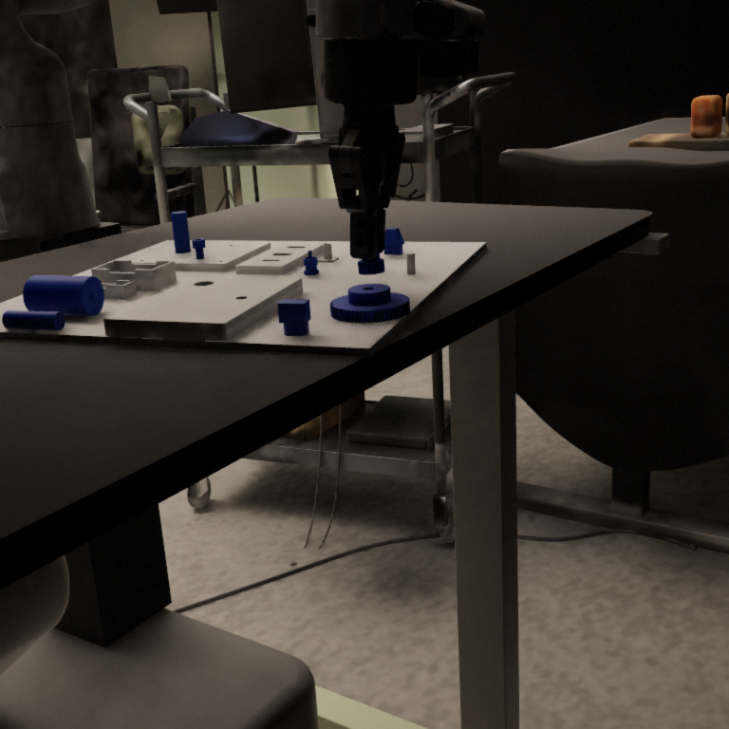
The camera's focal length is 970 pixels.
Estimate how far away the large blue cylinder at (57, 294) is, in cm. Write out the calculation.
Actual size ~ 6.6 cm
Opposite edges: (22, 294), (104, 296)
Size in the image = sqrt((104 - 22)**2 + (296 - 294)**2) = 82 px
Depth = focal length * actual size / size in the image = 970 * 6.6 / 82 = 78.1 cm
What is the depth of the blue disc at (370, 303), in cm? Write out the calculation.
Actual size ~ 6.3 cm
Opposite edges: (330, 303), (409, 303)
Size in the image = 409 - 330 = 79 px
Depth = focal length * actual size / size in the image = 970 * 6.3 / 79 = 77.4 cm
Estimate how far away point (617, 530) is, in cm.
235.6
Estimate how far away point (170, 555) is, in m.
2.382
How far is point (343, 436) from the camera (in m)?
2.511
